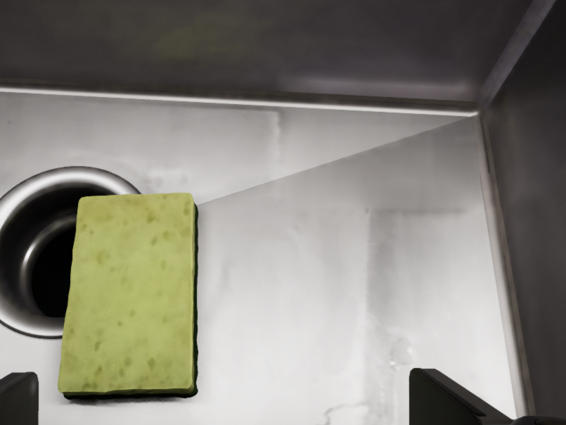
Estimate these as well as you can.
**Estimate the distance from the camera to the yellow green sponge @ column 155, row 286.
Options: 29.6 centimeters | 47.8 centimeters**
29.6 centimeters

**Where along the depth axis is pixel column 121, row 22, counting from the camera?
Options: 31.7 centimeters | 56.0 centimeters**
31.7 centimeters

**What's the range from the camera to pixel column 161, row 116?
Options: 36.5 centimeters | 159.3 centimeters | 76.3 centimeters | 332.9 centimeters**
36.5 centimeters

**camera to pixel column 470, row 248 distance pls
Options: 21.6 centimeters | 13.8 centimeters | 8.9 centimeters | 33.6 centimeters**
33.6 centimeters

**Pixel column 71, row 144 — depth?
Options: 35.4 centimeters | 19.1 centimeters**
35.4 centimeters

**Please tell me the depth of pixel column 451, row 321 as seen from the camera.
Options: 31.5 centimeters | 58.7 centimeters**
31.5 centimeters

